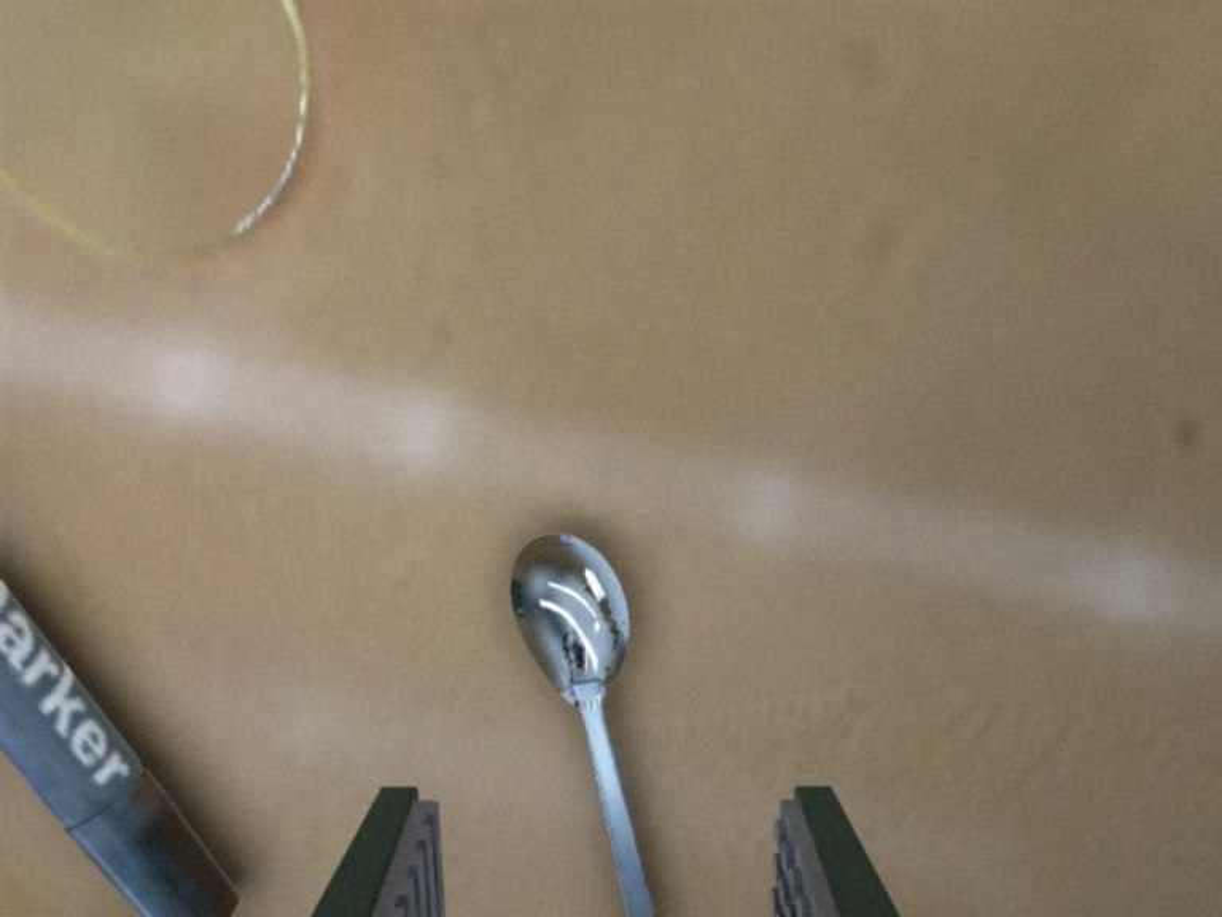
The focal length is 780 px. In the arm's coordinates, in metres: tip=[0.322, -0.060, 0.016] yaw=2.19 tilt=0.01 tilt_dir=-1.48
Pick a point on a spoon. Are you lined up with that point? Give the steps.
Spoon: at (576, 623)
Spot straight below the gripper: (610, 603)
Error right in the image ≈ -0.007 m
Error up in the image ≈ -0.007 m
Image right, in the arm's axes = (cos(yaw), sin(yaw)) = (cos(2.19), sin(2.19)) = (-0.580, 0.814)
Image up, in the arm's axes = (-sin(yaw), cos(yaw)) = (-0.814, -0.580)
Move = error right * image right + error up * image up = -0.007 * (-0.580, 0.814) + (-0.007) * (-0.814, -0.580) = (0.010, -0.002) m
New position = tip + move = (0.322, -0.060) + (0.010, -0.002) = (0.332, -0.062) m
Distance to move = sqrt(0.010^2 + (-0.002)^2) = 0.010 m
Lined up (within 0.02 m)? 0.010 < 0.02, so yes
